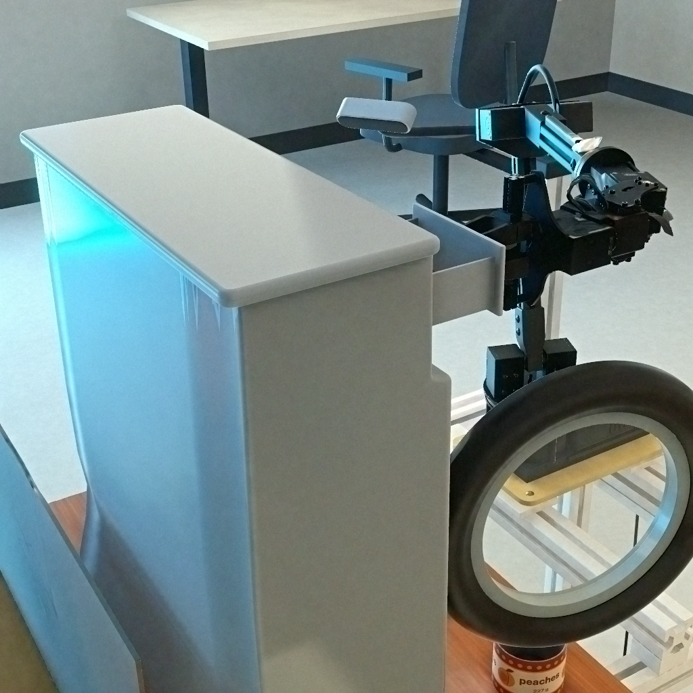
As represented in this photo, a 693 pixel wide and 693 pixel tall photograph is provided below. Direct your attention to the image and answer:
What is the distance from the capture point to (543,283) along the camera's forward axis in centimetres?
76.8

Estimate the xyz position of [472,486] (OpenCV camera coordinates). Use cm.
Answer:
(8.9, 9.9, 76.3)

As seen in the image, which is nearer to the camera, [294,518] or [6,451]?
[294,518]

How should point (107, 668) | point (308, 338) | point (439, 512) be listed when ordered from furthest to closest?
point (107, 668) → point (439, 512) → point (308, 338)

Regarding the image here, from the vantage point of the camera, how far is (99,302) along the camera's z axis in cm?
77.8

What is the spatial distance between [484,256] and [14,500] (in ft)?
2.04

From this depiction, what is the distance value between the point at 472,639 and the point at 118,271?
0.52 m

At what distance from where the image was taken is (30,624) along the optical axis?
4.063ft

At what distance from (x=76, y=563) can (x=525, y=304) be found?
1.710 feet

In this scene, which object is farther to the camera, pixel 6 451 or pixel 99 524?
pixel 6 451

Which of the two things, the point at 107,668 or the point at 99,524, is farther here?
the point at 99,524

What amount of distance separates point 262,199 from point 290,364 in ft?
0.44

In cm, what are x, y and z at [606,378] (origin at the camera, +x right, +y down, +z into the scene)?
(18.6, 2.3, 76.7)

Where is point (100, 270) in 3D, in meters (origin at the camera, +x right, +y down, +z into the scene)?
(-0.173, -0.054, 0.756)

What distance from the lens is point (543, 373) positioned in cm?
115.0

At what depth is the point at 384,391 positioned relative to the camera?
0.65m

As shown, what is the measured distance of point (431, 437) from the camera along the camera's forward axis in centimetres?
69.1

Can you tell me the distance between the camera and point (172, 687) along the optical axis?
0.84 metres

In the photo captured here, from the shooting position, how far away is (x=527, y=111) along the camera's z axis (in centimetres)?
101.6

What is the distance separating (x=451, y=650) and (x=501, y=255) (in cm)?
46.9

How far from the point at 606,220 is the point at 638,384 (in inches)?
4.77

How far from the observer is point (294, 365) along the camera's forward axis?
0.61 meters

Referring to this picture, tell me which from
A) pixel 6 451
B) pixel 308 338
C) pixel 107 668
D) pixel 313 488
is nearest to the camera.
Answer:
pixel 308 338
